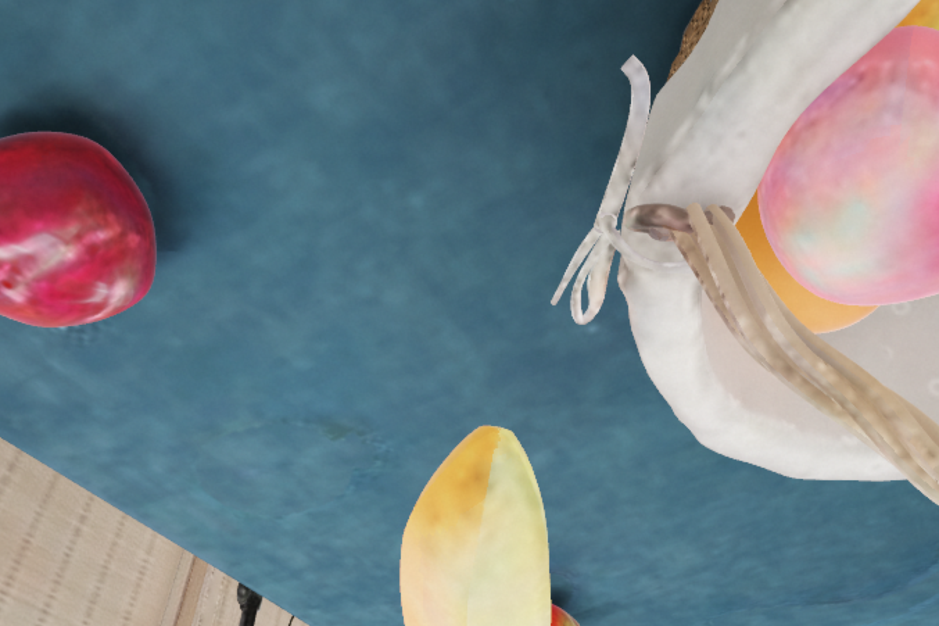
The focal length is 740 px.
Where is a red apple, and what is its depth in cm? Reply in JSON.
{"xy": [63, 196], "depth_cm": 27.3}
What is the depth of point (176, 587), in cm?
119.2
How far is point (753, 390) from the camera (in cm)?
28.8
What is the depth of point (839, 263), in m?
0.205
